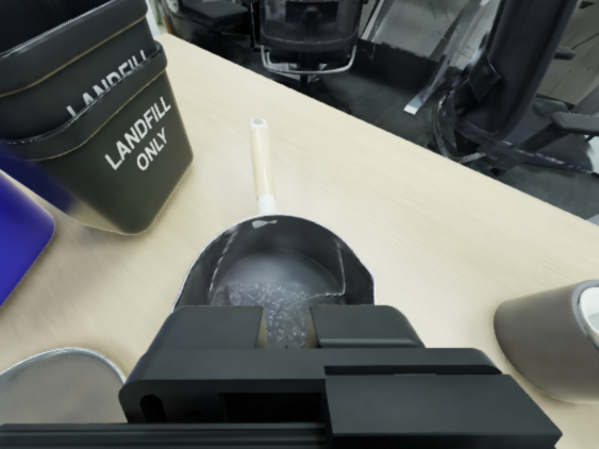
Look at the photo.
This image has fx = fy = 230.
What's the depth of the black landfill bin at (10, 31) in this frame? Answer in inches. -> 7.7
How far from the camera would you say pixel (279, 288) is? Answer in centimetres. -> 27.3
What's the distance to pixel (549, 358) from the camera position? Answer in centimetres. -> 22.3
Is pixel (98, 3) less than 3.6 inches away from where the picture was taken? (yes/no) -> no
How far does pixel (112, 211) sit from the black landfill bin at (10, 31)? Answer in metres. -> 0.186
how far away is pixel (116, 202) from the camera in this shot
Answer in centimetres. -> 23.2
